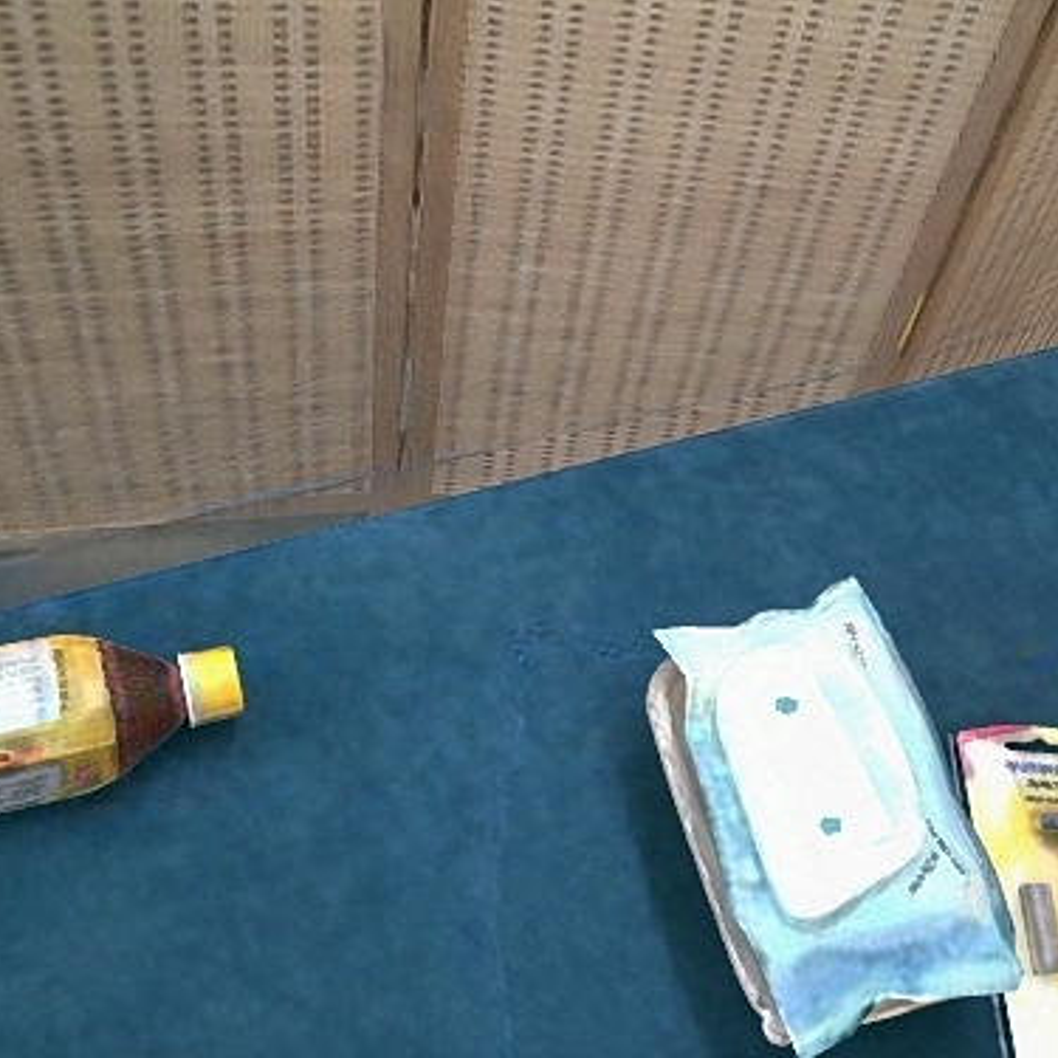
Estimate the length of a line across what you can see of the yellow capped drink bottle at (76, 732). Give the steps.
Actual span ≈ 7.0 cm
Edge pixels: (57, 635), (89, 792)
Span in pixels = √((89 - 57)² + (792 - 635)²) = 160 px
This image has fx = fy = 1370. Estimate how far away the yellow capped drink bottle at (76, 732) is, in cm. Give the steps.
Depth = focal length × actual span / span in pixels = 1370 × 7.0 / 160 = 59.9 cm
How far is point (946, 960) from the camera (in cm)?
57.2
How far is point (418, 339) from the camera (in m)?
1.373
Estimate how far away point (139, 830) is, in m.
0.606
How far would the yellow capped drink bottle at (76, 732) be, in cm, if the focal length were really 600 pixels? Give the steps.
Depth = focal length × actual span / span in pixels = 600 × 7.0 / 160 = 26.2 cm
